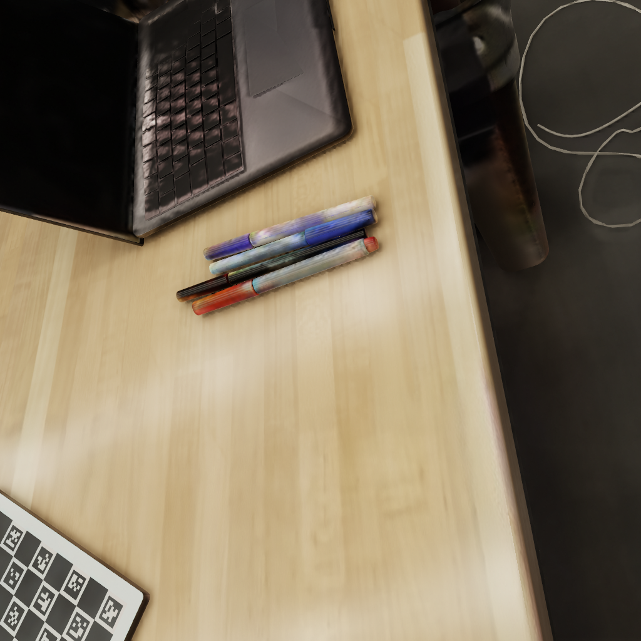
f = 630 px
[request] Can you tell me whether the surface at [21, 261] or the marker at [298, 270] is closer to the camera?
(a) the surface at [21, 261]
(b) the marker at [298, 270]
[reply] (b)
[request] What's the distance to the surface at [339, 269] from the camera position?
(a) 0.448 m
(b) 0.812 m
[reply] (a)
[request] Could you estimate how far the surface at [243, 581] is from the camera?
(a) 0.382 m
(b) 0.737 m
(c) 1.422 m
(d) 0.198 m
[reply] (a)
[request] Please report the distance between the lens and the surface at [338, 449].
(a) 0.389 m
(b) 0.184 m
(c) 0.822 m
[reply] (a)
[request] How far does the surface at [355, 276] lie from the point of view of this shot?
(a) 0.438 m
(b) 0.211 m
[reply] (a)
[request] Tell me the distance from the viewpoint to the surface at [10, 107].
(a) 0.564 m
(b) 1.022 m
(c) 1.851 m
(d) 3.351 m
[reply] (a)
